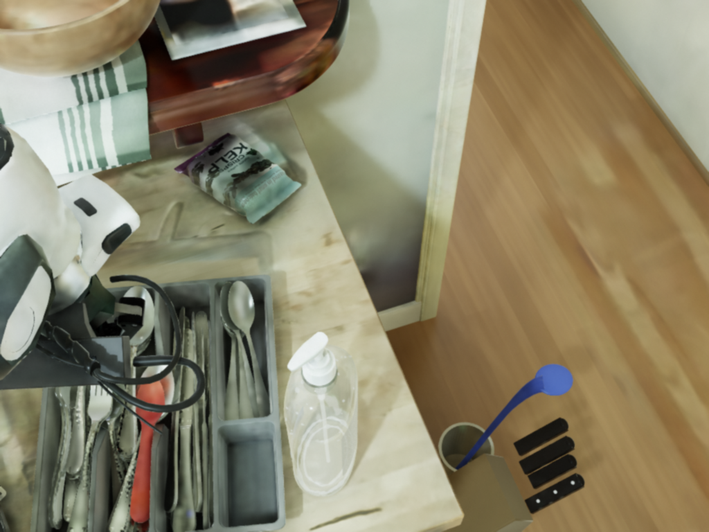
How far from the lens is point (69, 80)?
1.057 metres

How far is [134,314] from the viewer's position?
2.666 feet

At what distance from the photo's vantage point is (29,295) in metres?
0.605

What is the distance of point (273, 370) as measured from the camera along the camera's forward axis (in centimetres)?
98.1

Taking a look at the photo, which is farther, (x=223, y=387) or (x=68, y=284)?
(x=223, y=387)

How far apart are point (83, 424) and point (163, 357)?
12.19 inches

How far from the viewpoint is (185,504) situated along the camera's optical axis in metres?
0.921

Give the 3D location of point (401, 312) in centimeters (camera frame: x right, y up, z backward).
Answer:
(10.9, -10.9, -205.2)

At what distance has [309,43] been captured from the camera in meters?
1.104

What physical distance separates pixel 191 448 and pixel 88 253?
0.345 m

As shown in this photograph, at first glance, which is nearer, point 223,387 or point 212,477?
point 212,477

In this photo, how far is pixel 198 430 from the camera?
3.172 feet

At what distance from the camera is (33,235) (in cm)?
62.5

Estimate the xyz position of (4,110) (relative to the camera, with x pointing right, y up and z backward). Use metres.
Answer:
(-0.411, 0.183, -1.029)

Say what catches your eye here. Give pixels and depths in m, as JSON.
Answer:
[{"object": "kelp snack packet", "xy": [244, 181], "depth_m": 1.133}, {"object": "clear pump bottle", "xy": [322, 431], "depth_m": 0.799}, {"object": "silver utensil", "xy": [77, 429], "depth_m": 0.965}, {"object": "knife", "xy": [171, 491], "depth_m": 0.924}]

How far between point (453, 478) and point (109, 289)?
0.881 metres

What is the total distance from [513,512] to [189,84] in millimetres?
979
